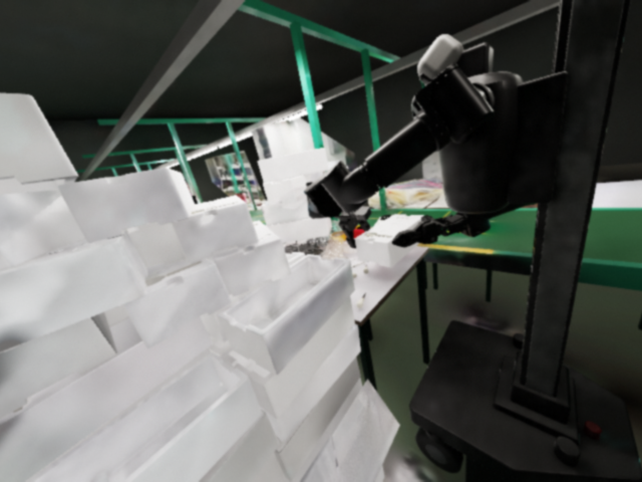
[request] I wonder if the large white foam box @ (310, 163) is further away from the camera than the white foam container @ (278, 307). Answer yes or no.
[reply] yes
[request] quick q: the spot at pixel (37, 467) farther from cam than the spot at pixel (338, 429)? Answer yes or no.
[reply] no
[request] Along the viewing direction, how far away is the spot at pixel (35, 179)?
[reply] 336 mm
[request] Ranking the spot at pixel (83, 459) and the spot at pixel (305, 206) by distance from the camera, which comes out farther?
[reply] the spot at pixel (305, 206)
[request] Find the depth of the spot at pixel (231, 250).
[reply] 603 mm
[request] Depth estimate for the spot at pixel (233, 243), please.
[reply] 599 mm
